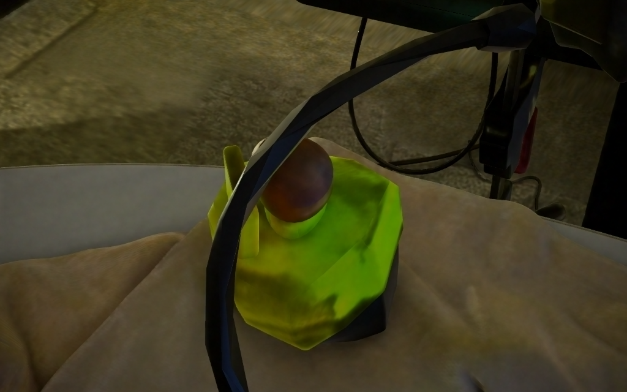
**Guess how far the surface at column 616, row 202 is from the lens. In centimeters, please. Leave out the unit.**
63.8

**Quick sanity check: the surface at column 150, row 316 more than 30 centimetres out from the camera? Yes or no?**
yes

**does the surface at column 68, row 37 exceed 140 centimetres in distance from the camera
Yes or no?**
yes

